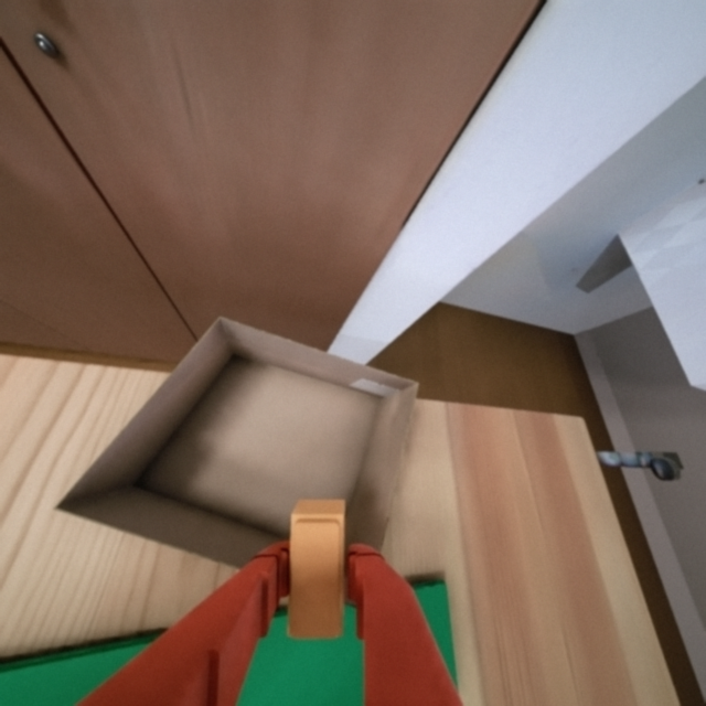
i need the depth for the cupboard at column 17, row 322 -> 53.0 centimeters
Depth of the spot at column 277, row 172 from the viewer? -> 22.5 centimeters
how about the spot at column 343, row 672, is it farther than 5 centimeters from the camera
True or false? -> true
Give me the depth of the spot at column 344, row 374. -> 16.3 centimeters
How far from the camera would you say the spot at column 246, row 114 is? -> 18.6 centimeters
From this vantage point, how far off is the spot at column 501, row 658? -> 16.2 centimeters
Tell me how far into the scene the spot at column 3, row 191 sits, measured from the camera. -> 25.0 centimeters
